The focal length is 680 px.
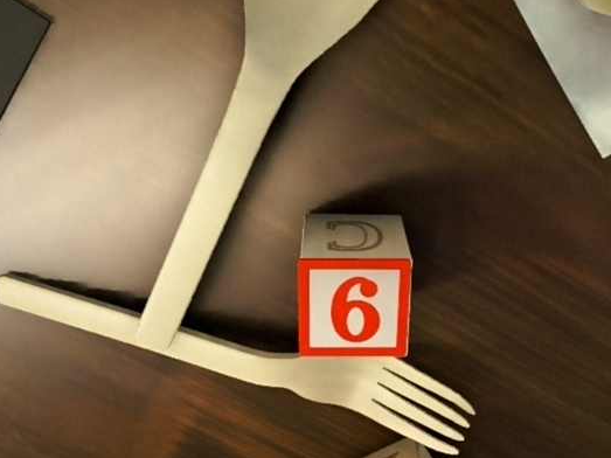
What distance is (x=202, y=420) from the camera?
235 mm

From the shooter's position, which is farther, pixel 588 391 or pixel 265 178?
pixel 588 391

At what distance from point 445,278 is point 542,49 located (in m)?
0.07

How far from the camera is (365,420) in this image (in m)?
0.23

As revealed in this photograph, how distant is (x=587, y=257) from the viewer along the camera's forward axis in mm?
202

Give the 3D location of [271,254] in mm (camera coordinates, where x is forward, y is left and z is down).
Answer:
(208, 10, 7)

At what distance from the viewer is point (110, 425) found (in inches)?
9.39

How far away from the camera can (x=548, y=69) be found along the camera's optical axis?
180 mm

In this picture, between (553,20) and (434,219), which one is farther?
(434,219)

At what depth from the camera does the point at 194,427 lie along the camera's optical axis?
0.776 feet

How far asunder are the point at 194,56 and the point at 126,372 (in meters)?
0.11

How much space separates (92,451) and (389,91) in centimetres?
16.0

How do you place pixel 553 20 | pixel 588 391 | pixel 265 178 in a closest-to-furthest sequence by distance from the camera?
1. pixel 553 20
2. pixel 265 178
3. pixel 588 391

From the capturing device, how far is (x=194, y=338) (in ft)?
0.69

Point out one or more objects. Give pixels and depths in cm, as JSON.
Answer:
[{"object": "fork", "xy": [333, 388], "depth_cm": 22.2}]

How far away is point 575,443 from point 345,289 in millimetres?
114

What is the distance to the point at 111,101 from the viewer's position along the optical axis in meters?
0.19

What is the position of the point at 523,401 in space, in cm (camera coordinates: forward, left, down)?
(22.4, -7.3, 5.7)
